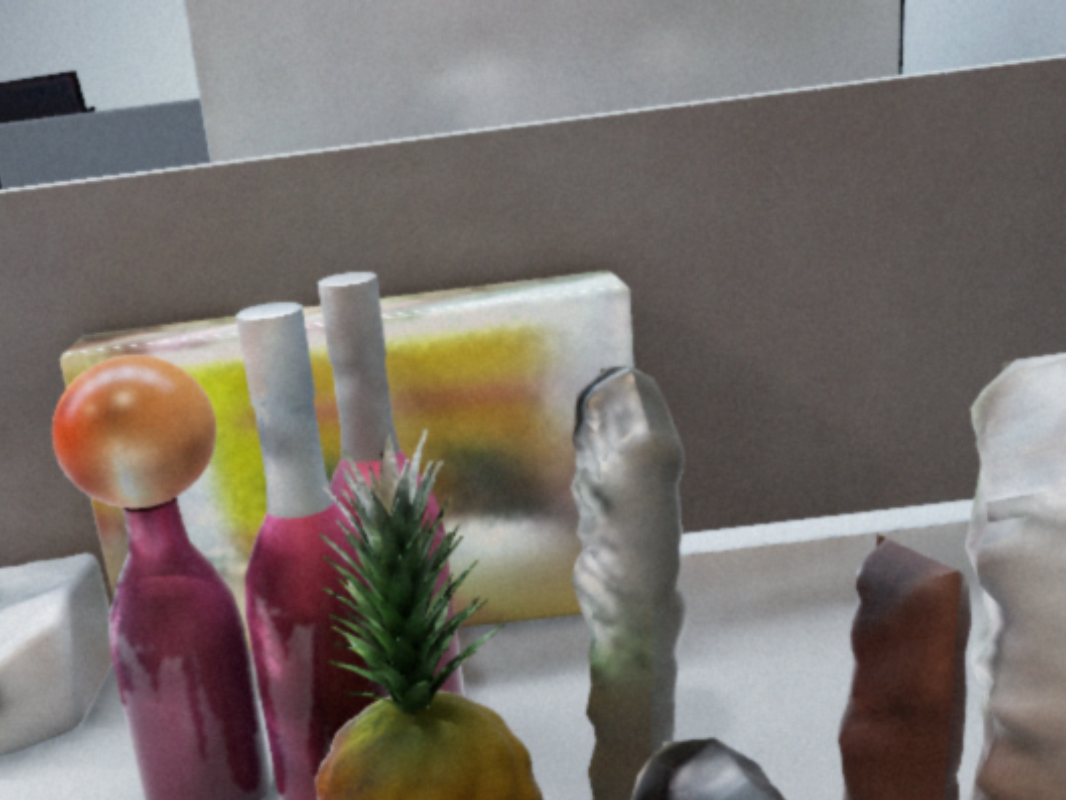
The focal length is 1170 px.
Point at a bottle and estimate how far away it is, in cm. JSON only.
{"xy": [168, 665], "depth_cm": 62.8}
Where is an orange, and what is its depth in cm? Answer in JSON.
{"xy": [99, 442], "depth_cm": 58.1}
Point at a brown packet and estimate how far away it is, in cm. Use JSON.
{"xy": [907, 597], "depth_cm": 46.5}
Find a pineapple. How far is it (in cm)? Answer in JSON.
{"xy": [434, 744], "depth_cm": 53.2}
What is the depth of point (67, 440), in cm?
59.0
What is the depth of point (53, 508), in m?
0.902
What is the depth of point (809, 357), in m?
0.873
